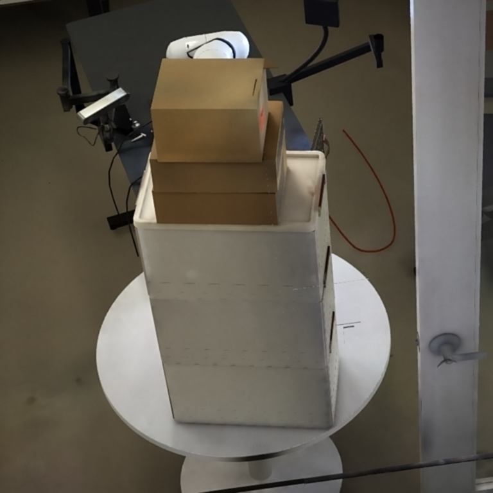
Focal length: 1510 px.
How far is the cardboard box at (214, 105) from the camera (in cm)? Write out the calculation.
Physical span ~ 26.5 cm
Opposite edges: (214, 58), (214, 162)
Span in the image = 162 - 58 = 104 px
Depth = focal length * physical span / span in the image = 1510 * 26.5 / 104 = 384.8 cm
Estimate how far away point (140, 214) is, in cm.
392.4
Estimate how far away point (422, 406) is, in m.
4.43
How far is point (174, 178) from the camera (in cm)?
376.2
